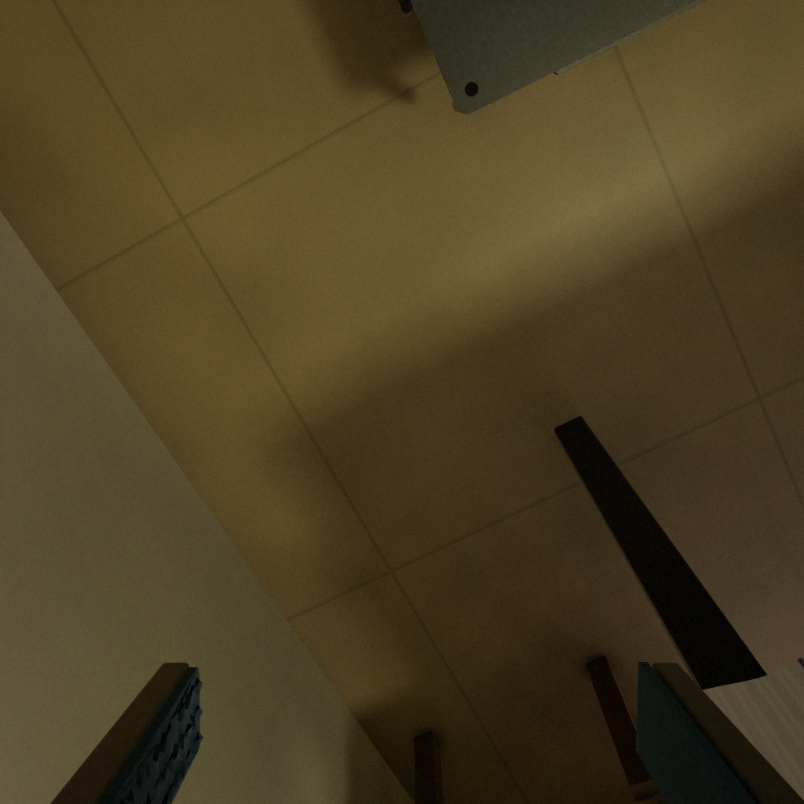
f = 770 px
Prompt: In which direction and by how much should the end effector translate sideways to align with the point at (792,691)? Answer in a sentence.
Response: To be in line with the point at (792,691), the fingertips should slide 23.7cm to the right.

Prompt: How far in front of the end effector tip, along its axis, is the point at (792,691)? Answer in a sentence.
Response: The forward offset of the point at (792,691) from the gripper's fingertips along the tool axis is 29.6cm.

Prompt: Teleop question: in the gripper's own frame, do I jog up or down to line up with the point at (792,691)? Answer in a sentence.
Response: To aim directly at the point at (792,691), the end effector must shift, in its own frame, down.

